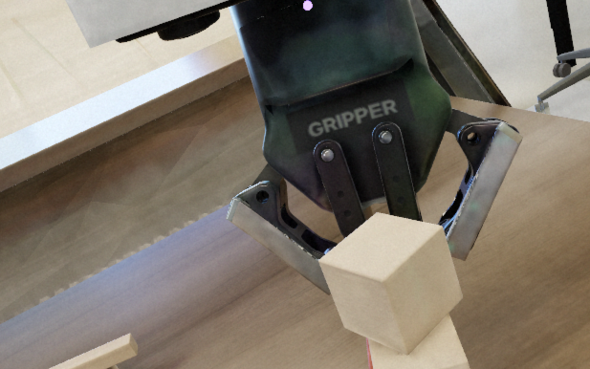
Guess how far the point at (150, 10) is from the lens.
Answer: 17.2 centimetres
Find the depth of the point at (100, 51).
Answer: 61.2 centimetres
Let me know whether the point at (167, 193) is farther from the camera than 30 centimetres.
Answer: yes
Next: depth of the point at (569, 209) minus depth of the point at (291, 230).
Answer: 10.7 centimetres
